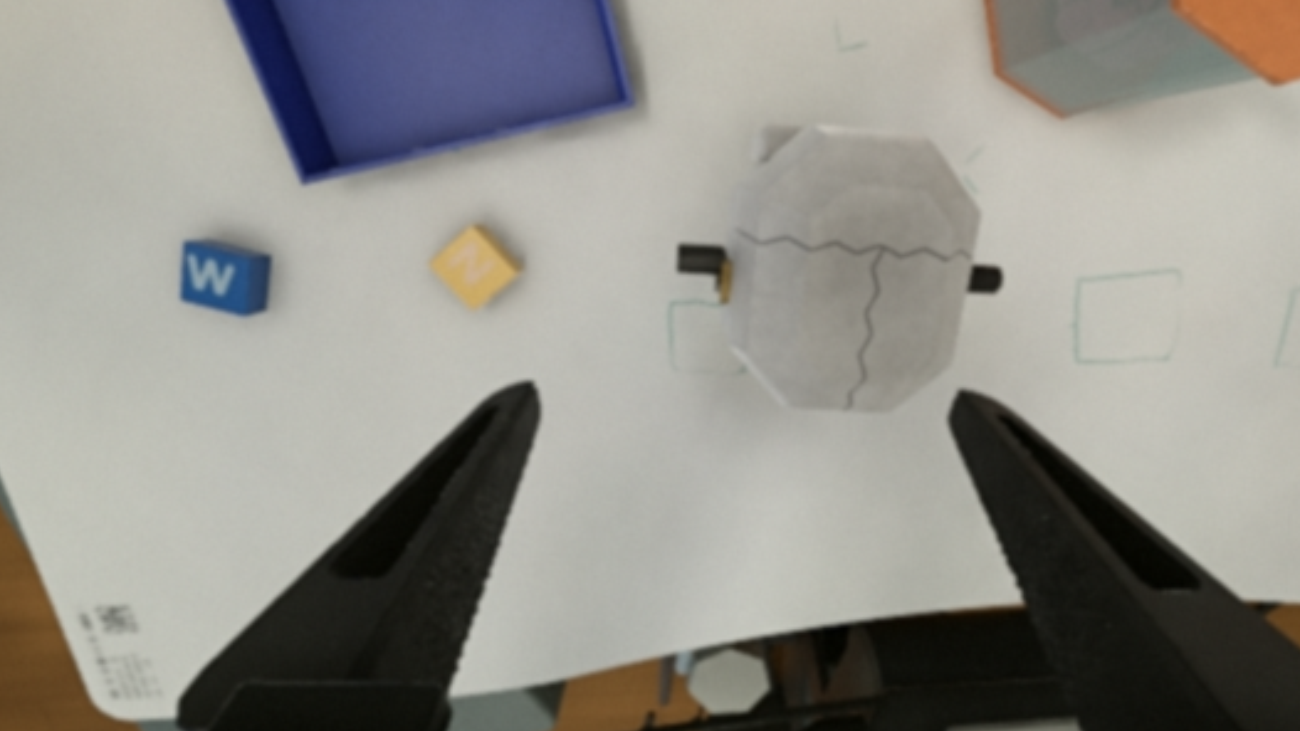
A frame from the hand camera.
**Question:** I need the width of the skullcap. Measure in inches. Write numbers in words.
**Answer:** three inches

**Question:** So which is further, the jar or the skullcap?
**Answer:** the jar

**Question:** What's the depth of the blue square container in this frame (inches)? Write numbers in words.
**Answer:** ten inches

